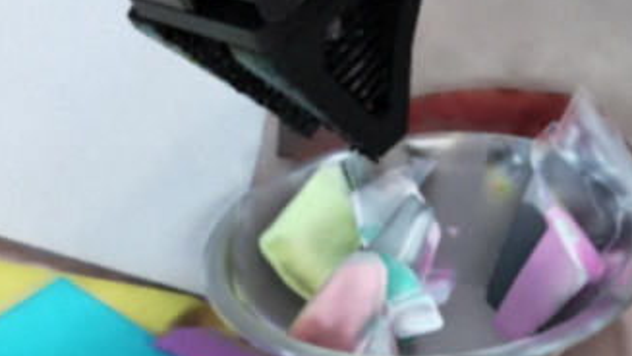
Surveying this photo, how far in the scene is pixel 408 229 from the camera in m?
0.444

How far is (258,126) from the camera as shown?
49.1 cm

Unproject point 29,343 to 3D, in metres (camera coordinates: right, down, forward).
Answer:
(-0.125, 0.072, 0.470)

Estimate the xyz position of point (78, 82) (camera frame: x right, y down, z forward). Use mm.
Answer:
(-116, -47, 531)

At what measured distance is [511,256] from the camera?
1.529 ft

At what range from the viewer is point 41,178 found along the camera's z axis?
53.6cm

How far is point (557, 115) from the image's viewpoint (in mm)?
557

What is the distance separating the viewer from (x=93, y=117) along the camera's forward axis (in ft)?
1.726

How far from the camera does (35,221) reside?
21.06 inches

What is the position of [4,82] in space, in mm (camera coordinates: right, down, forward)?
(-158, -49, 549)

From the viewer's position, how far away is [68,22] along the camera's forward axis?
53.6cm

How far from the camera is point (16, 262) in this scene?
1.776ft
